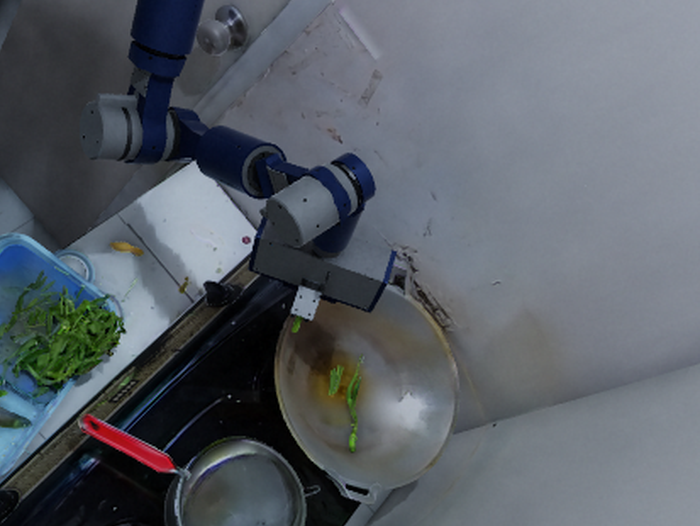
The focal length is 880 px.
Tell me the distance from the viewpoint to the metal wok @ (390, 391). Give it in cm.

130.9 cm from the camera.

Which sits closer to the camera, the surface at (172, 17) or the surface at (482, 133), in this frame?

The closer one is the surface at (172, 17).

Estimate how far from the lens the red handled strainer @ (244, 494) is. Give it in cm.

The depth is 111.5 cm.

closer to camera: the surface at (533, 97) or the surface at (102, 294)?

the surface at (533, 97)

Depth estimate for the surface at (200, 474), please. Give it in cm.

The depth is 108.7 cm.

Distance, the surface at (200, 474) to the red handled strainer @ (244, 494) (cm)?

Estimated: 6.6 cm.

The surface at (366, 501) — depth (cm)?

Approximately 112.4 cm.

